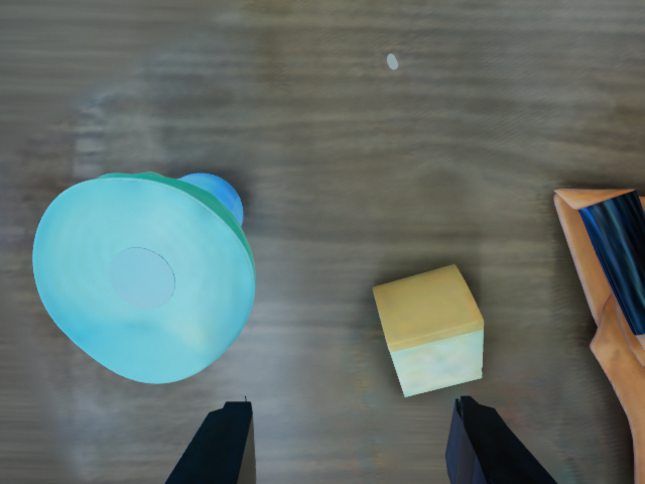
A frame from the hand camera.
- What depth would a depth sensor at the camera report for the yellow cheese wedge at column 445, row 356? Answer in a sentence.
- The camera is 20.0 cm from the yellow cheese wedge at column 445, row 356.
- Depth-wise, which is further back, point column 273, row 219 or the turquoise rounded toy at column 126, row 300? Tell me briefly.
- Point column 273, row 219, by depth.
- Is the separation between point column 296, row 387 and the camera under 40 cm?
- yep
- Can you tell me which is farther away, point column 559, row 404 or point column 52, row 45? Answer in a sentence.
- The more distant is point column 559, row 404.
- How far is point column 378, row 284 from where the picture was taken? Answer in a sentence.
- The depth is 21.4 cm.
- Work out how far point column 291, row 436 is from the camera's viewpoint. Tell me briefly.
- 23.9 cm.
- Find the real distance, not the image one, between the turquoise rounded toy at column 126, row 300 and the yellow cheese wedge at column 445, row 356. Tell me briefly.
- About 12.7 cm.
